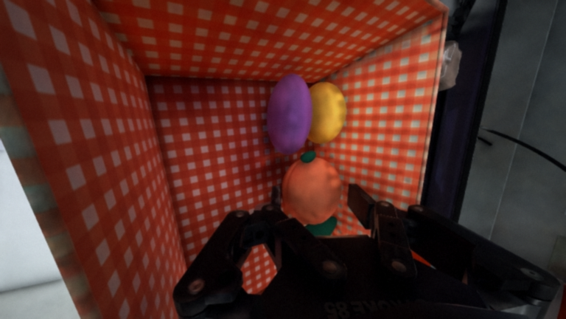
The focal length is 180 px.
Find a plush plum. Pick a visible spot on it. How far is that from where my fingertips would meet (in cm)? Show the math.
Where the fingertips would meet: at (312, 192), depth: about 17.1 cm
Plush plum: at (290, 93), depth: about 12.2 cm
Forward = object depth - fingertip depth = 12.2 - 17.1 = -4.9 cm
Right of the fingertips: about -2.2 cm
Down from the fingertips: about -7.5 cm
Straight-line distance = sqrt(forward^2 + right^2 + down^2) = sqrt((-4.9)^2 + (-2.2)^2 + (-7.5)^2) = 9.2 cm
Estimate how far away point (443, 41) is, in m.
0.11
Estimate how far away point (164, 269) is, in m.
0.09
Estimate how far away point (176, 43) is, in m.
0.09
